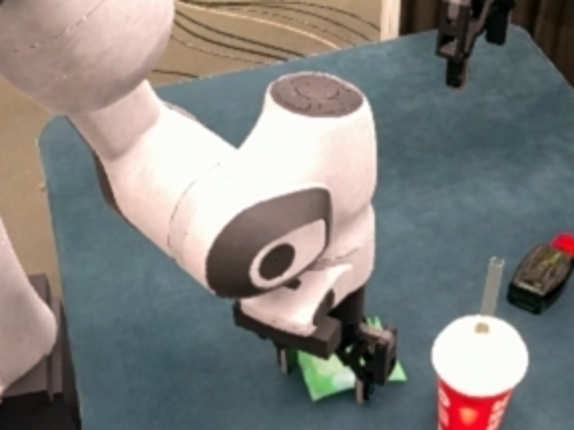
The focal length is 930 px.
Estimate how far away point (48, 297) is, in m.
1.038
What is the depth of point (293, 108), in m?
0.656
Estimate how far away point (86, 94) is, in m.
0.493
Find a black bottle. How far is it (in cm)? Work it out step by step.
Position in the image: (527, 287)
Edges: (517, 266), (564, 290)
Apparent size = sqrt((564 - 517)^2 + (290 - 266)^2) = 53 px
Actual size: about 5.4 cm
Distance from the camera = focal length * actual size / apparent size = 930 * 5.4 / 53 = 94.8 cm
